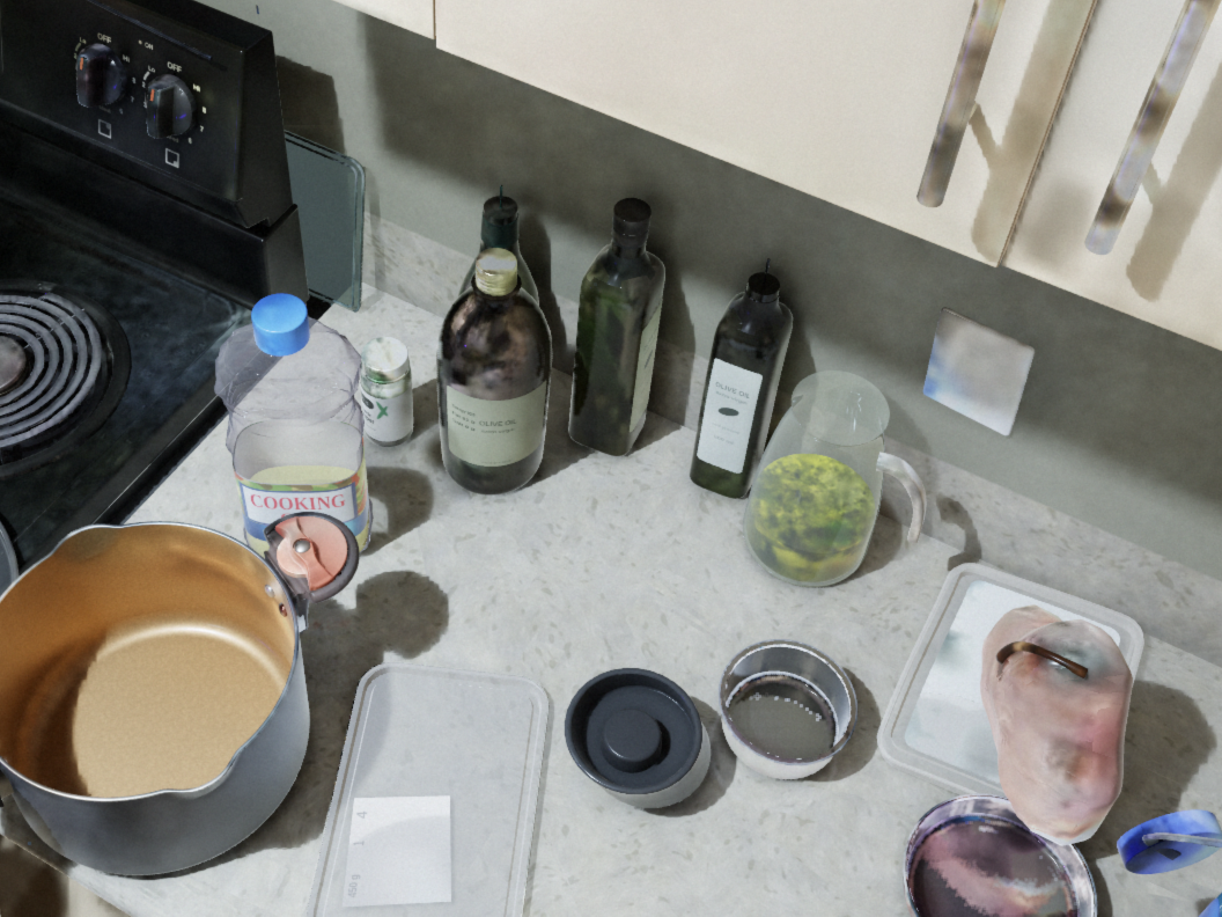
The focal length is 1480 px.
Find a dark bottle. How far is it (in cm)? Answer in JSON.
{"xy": [491, 394], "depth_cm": 121.0}
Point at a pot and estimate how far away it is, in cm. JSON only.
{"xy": [111, 633], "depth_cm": 118.8}
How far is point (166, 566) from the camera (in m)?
1.155
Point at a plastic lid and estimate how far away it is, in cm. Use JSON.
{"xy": [405, 755], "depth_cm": 113.9}
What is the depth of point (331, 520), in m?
1.115
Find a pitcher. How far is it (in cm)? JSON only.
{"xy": [824, 534], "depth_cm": 121.2}
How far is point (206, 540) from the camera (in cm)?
112.3
